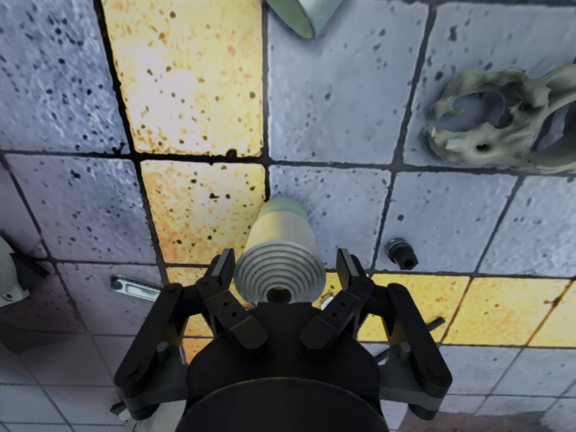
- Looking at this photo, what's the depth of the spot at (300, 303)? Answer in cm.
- ~12.6 cm.
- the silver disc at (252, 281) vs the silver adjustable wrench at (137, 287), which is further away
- The silver adjustable wrench.
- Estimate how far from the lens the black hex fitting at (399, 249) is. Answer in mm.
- ~287 mm.
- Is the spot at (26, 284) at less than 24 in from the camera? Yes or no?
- Yes.
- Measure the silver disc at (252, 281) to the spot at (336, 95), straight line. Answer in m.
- ~0.202 m.
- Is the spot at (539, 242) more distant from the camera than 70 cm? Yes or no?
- No.
